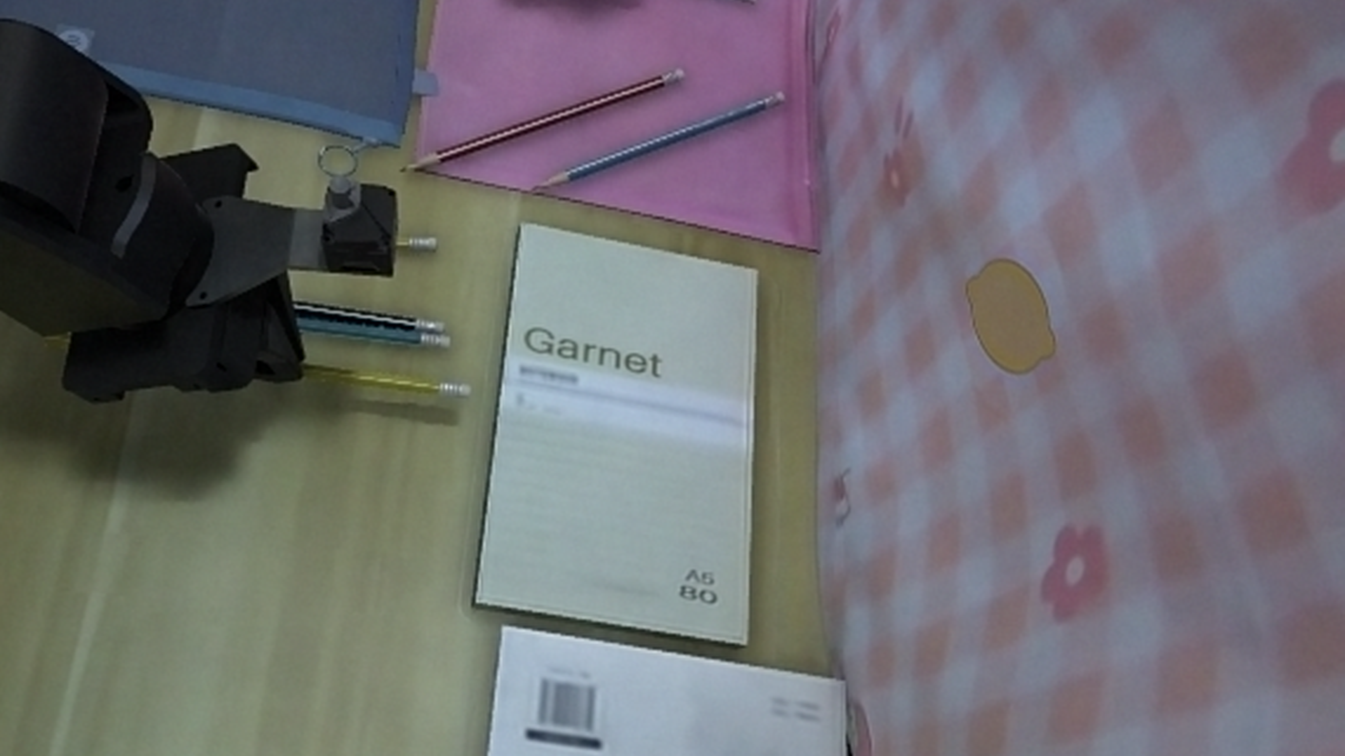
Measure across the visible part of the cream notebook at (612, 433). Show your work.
Physical size ≈ 13.7 cm
Opposite edges: (495, 419), (753, 451)
Size in the image = √((753 - 495)² + (451 - 419)²) = 260 px
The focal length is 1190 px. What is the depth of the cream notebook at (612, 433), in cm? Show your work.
Distance = focal length · physical size / size in the image = 1190 · 13.7 / 260 = 62.7 cm
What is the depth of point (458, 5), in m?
0.69
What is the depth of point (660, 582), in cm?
58.1
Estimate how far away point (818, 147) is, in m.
0.73
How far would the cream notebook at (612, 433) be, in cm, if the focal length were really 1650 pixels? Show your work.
Distance = focal length · physical size / size in the image = 1650 · 13.7 / 260 = 86.9 cm
